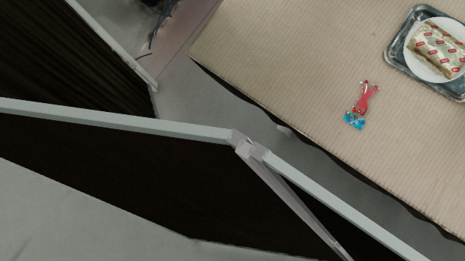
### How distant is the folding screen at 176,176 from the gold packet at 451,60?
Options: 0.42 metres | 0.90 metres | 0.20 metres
0.90 metres

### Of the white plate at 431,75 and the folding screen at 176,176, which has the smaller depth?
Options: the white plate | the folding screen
the folding screen

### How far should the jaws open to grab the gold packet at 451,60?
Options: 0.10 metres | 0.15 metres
0.10 metres

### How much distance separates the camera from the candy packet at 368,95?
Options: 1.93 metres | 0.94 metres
1.93 metres

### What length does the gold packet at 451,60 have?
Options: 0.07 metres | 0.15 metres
0.15 metres

